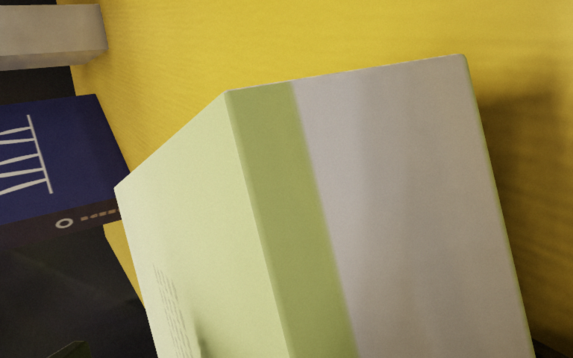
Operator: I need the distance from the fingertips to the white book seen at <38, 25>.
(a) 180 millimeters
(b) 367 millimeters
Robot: (b)
